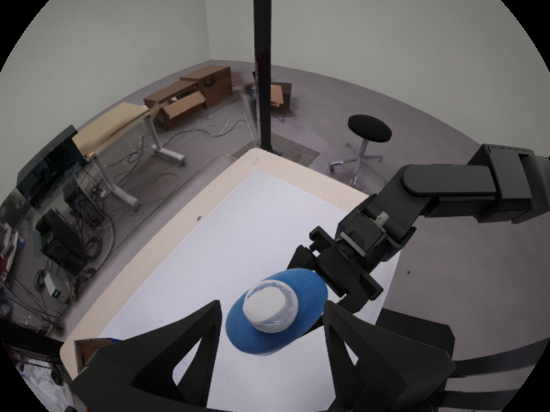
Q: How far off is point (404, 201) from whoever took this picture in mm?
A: 222
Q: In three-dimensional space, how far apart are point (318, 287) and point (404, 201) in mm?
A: 160
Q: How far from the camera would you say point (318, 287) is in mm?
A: 147
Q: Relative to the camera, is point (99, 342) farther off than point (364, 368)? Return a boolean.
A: False
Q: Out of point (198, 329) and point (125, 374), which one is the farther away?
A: point (198, 329)
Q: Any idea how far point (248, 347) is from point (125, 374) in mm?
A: 106
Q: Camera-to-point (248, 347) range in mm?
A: 120
